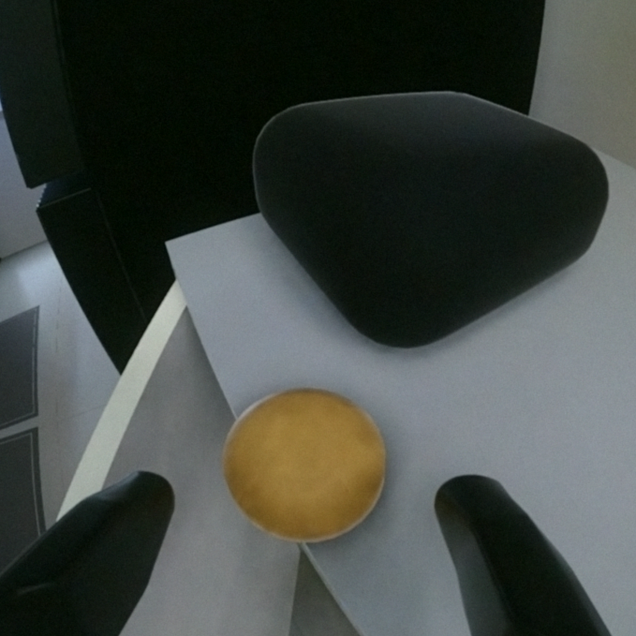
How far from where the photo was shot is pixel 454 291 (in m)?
0.13

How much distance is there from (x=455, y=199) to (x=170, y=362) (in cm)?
18.2

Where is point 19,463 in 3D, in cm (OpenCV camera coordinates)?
(-119.7, 60.8, 113.7)

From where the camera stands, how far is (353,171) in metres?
0.14

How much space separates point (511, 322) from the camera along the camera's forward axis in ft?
0.63

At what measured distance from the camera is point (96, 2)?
17.3cm

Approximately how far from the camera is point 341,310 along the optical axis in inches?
6.46

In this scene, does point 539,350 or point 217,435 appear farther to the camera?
point 217,435

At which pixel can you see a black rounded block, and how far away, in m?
(430, 199), 0.120 m

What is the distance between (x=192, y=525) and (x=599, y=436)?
270 mm

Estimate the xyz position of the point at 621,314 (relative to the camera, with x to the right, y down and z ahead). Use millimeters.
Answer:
(192, 2, 189)

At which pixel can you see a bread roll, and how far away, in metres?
(281, 470), 0.109 metres

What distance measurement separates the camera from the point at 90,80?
21.1 cm

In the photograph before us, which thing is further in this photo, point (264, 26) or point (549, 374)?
point (264, 26)

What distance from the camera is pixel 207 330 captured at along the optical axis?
0.642ft

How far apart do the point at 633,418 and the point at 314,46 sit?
356 mm

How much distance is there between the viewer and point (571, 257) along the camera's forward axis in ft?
0.59

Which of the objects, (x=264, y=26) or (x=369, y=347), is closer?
(x=369, y=347)

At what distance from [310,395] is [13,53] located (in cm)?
30.6
